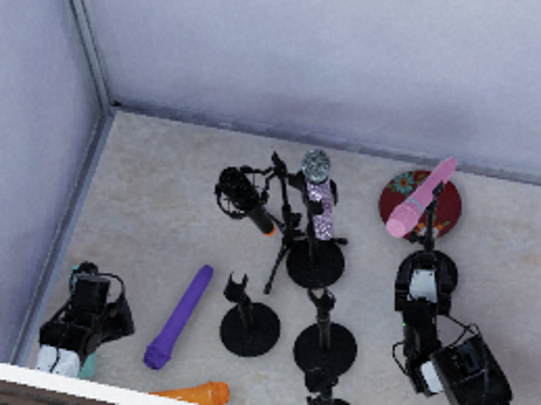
The estimated depth of the point at x=182, y=13 from the camera is 3.02 m.
The Euclidean distance from the point at x=140, y=90 to the black tripod stand at x=291, y=220 measures 0.46 m.
The distance between the lens and the point at x=140, y=90 is 3.30 m.
The point at x=36, y=270 is at a depth of 3.15 m.
In camera coordinates, the black tripod stand at x=291, y=220 has a depth of 3.07 m.
Going straight from the pink microphone at x=412, y=205 to the glittery purple microphone at x=310, y=165 covers 0.19 m.
